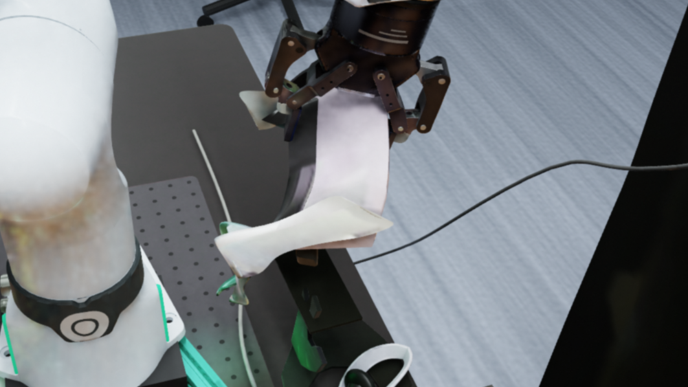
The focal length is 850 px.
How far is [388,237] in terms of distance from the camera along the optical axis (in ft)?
7.682

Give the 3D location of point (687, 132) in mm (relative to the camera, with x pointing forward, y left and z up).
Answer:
(980, -397, 70)

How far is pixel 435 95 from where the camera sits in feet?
2.284

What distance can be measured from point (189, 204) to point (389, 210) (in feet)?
4.425

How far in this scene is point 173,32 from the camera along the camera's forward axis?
1465mm

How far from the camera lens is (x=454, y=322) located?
2.124 meters

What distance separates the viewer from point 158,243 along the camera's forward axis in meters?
1.064

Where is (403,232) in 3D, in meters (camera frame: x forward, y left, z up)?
(2.363, -0.165, -0.107)

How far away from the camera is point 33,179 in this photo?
0.562 metres

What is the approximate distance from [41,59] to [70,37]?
4.1 cm

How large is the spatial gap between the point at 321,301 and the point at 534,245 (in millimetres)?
1614

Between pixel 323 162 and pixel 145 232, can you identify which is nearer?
pixel 323 162

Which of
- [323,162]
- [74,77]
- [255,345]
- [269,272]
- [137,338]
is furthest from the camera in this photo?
[269,272]

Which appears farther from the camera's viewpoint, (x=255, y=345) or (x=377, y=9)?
(x=255, y=345)

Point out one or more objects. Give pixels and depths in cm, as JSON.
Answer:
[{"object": "black handle", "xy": [358, 384], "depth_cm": 87.6}]

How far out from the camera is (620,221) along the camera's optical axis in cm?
111.7

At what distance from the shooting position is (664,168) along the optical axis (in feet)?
2.839

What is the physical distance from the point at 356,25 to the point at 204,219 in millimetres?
527
